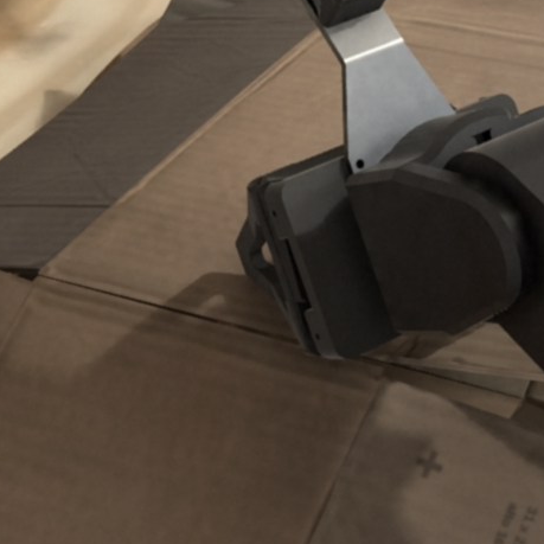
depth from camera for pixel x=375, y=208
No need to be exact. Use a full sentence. The photo places pixel x=375, y=208 at a depth of 0.58 metres.
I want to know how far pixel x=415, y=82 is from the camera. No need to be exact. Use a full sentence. The estimated depth of pixel x=415, y=82 from the camera is 0.62 metres.
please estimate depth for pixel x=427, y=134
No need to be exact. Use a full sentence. From where the picture was taken, pixel x=427, y=134 is about 0.58 metres away.
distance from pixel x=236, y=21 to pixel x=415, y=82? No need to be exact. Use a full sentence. A straight line from pixel x=236, y=21 to pixel x=415, y=82 would be 0.32 metres long.
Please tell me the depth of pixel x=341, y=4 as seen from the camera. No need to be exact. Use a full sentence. The distance between the lens and pixel x=341, y=4 is 0.60 metres.
